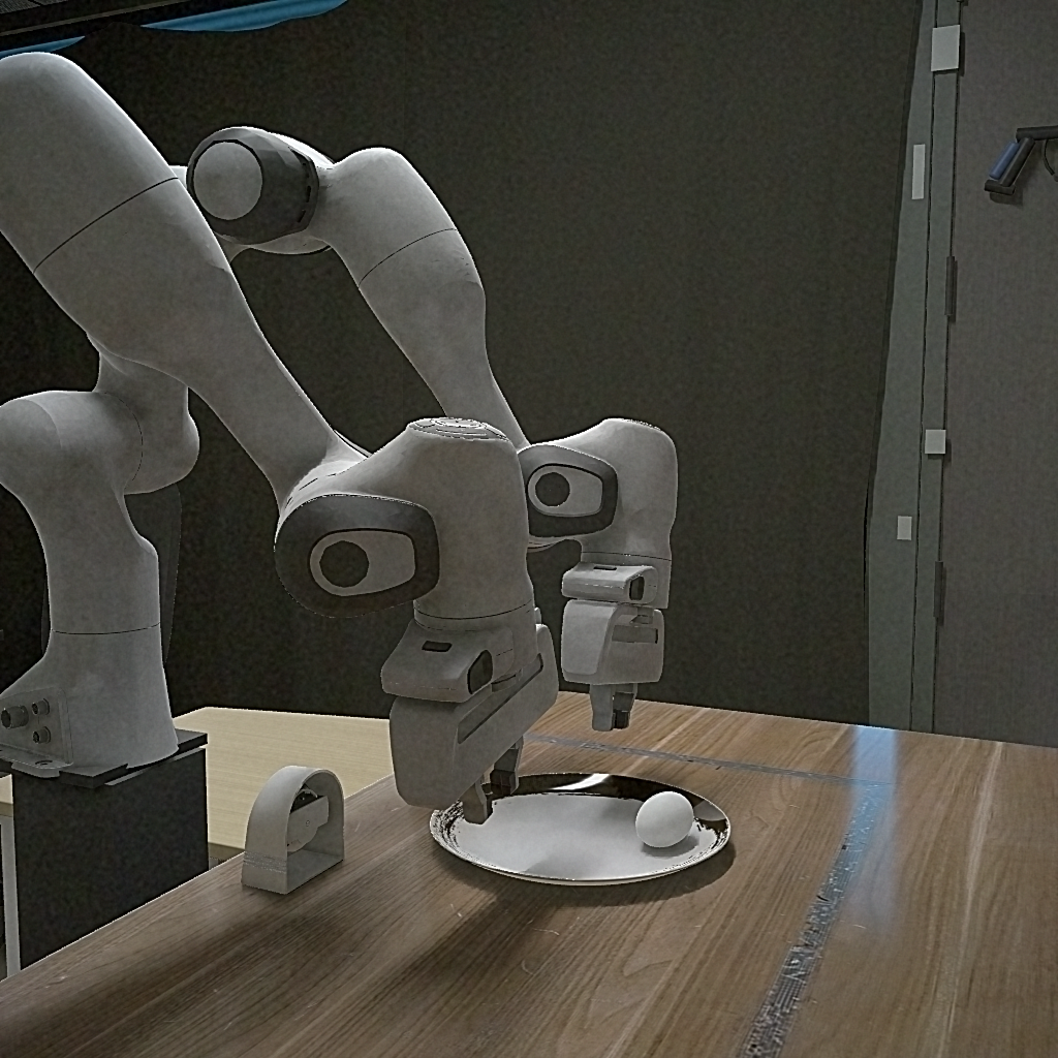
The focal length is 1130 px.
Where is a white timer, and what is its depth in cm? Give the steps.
Location: (297, 849)
Edge pixels: (289, 892), (305, 766)
Apparent size = sqrt((305 - 289)^2 + (892 - 766)^2) = 127 px
Real size ≈ 9.6 cm
Depth = focal length * real size / apparent size = 1130 * 9.6 / 127 = 85.4 cm
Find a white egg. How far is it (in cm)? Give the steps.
Location: (662, 811)
Edge pixels: (636, 819), (693, 819)
Apparent size = 693 - 636 = 57 px
Real size ≈ 4.9 cm
Depth = focal length * real size / apparent size = 1130 * 4.9 / 57 = 97.1 cm
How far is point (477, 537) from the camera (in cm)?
77.1
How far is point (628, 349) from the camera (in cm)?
262.7
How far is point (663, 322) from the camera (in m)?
2.570
